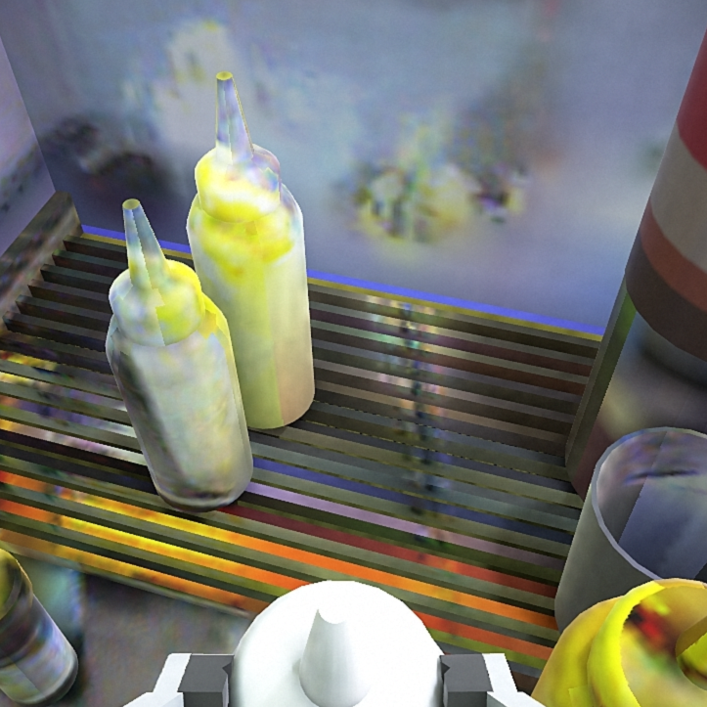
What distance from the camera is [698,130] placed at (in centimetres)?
25.6

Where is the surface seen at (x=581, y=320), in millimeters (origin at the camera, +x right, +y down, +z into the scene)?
(192, -28, 676)

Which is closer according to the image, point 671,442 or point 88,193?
point 671,442

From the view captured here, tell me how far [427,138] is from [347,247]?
0.136 m

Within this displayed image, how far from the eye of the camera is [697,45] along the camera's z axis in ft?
1.593

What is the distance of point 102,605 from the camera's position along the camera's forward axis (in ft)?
1.281

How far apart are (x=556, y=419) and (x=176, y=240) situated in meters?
0.430

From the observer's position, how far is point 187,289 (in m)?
0.316

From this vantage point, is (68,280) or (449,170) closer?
(68,280)

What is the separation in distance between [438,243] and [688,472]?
14.37 inches

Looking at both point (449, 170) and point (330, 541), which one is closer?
point (330, 541)

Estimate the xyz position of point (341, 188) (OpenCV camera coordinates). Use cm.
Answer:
(-0.9, -13.2, 64.4)

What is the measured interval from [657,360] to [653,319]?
0.73 inches

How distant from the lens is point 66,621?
386 millimetres

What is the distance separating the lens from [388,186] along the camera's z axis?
63.0 centimetres

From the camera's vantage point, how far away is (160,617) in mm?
386

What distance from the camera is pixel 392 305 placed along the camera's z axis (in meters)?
0.506
